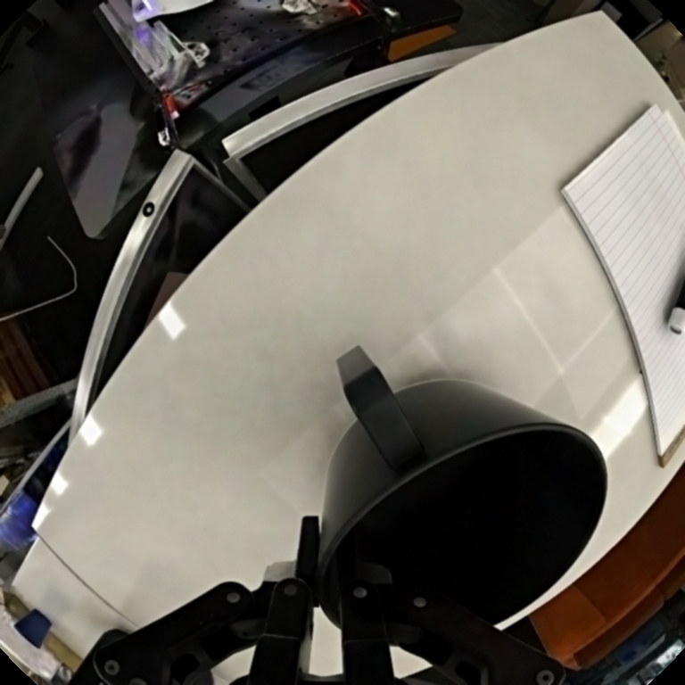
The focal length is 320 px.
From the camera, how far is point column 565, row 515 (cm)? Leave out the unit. 11.6
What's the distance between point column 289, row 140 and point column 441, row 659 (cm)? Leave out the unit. 37.5
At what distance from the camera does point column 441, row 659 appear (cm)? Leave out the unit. 6.3
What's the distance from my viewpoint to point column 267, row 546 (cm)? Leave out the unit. 19.3
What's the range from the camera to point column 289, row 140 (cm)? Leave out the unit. 26.6
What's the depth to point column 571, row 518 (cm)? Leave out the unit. 11.1
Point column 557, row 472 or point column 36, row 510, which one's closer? point column 557, row 472
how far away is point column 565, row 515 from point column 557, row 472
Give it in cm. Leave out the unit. 2.4
